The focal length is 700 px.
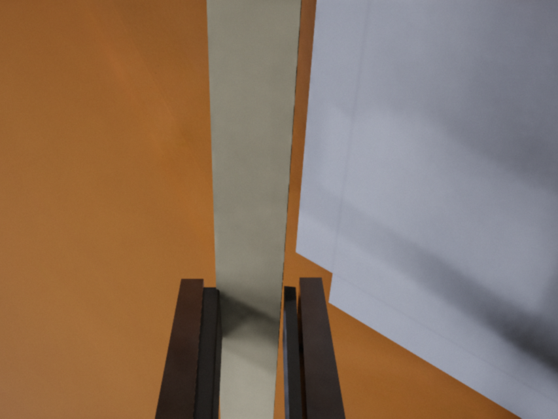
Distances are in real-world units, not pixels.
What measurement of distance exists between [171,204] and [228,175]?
0.144m

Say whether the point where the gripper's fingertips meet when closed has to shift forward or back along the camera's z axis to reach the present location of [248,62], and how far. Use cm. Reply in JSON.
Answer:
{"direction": "back", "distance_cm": 4.0}

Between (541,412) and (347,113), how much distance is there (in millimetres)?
91

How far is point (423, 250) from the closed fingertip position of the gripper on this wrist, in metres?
0.059

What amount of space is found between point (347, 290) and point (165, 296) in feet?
0.374

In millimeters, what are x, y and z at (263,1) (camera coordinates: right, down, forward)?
(-2, -25, 85)

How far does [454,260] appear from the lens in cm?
16.9

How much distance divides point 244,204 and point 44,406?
1.619ft

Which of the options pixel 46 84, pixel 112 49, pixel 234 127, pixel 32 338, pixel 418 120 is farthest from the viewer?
pixel 32 338

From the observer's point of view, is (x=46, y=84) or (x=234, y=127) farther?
(x=46, y=84)

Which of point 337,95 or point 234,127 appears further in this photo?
point 337,95

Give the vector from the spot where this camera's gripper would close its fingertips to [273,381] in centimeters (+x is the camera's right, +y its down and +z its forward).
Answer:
(0.4, 1.6, 0.9)

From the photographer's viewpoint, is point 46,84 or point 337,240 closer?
point 337,240

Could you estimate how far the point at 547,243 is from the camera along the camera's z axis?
0.490ft

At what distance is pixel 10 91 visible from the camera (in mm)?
276

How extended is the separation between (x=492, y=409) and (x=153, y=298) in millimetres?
155

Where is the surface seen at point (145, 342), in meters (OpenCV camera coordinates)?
(-0.064, 0.064, 0.334)

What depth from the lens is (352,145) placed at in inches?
6.65

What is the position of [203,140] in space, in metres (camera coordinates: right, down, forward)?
(-0.023, -0.021, 0.213)

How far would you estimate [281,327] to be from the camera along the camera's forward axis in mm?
246

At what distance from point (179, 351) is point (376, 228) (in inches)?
3.11

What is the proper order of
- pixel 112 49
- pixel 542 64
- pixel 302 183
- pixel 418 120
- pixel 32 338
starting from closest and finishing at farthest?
pixel 542 64 < pixel 418 120 < pixel 302 183 < pixel 112 49 < pixel 32 338

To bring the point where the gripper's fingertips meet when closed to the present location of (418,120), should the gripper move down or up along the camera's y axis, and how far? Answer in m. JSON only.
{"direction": "up", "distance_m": 0.038}

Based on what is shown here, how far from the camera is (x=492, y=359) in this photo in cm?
17.9

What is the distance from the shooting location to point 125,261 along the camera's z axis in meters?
0.297

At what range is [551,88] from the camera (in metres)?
0.130

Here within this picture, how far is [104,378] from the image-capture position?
1.328ft
